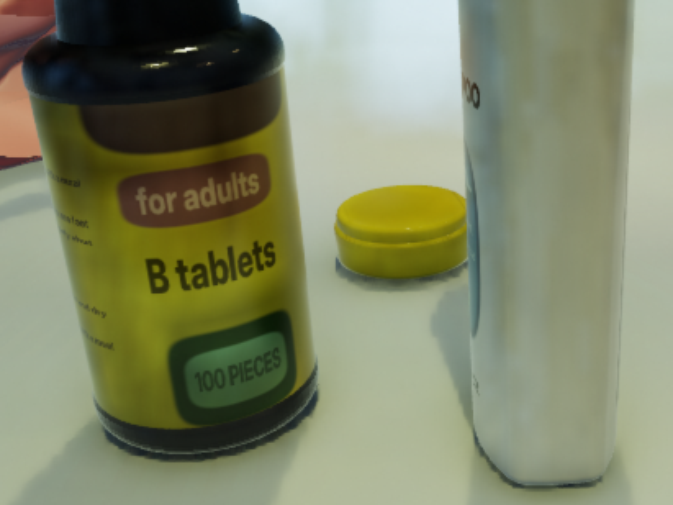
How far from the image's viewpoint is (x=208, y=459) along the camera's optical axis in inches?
8.06

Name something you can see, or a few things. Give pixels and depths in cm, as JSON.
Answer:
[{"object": "white bottle", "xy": [564, 279], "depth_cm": 16.6}]

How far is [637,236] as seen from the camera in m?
0.293

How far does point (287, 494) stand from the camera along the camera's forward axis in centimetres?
19.1

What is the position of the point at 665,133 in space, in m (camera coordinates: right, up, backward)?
(0.132, 0.048, -0.387)

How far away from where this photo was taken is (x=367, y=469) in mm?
196

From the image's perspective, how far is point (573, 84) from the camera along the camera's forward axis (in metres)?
0.153

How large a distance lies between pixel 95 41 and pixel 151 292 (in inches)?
1.84

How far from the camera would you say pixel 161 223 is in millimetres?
183

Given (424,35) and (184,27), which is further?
(424,35)

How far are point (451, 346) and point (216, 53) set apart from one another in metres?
0.099

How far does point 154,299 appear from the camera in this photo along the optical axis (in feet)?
0.622

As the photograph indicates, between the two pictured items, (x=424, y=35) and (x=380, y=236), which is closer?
(x=380, y=236)

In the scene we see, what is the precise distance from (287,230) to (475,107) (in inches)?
2.02

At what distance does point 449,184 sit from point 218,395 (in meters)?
0.174

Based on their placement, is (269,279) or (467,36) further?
(269,279)

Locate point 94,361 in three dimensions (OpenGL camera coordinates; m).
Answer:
(-0.050, -0.022, -0.205)

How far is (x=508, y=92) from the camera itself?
0.155m
